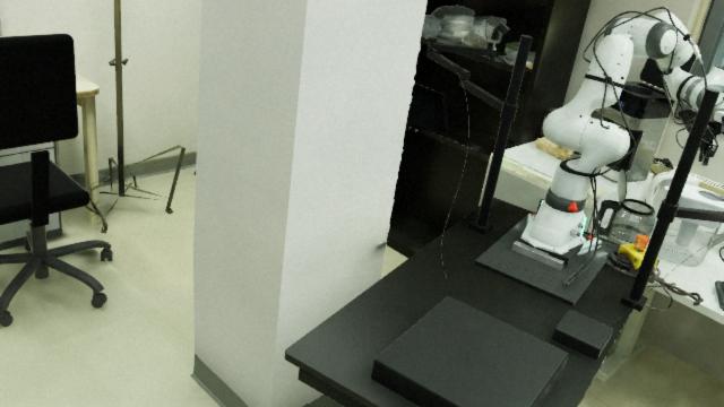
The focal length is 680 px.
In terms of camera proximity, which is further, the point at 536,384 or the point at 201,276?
the point at 201,276

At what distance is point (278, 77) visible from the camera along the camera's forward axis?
184.3cm

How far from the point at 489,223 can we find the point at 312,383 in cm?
93.8

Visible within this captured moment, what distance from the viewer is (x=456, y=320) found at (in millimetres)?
1666

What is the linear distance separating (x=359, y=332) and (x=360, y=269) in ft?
2.15

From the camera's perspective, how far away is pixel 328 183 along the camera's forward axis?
2024 millimetres

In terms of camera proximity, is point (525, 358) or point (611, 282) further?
point (611, 282)

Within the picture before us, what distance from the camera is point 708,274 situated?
2.41 meters

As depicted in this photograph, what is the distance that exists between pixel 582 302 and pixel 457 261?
1.210 feet

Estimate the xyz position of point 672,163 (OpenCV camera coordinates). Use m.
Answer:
(1.346, -0.174, 2.964)

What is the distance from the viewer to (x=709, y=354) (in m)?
3.03

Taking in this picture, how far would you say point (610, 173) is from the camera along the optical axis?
2715 millimetres

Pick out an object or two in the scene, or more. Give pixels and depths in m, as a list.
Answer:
- yellow emergency stop box (634,253): 2.103 m

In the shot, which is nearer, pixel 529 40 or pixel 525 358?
pixel 525 358

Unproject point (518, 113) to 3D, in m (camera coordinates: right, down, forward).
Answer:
(0.759, -0.436, 3.313)

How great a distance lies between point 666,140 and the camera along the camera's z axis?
2957mm

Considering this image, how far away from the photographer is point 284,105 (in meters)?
1.85

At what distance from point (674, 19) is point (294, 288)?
4.576 feet
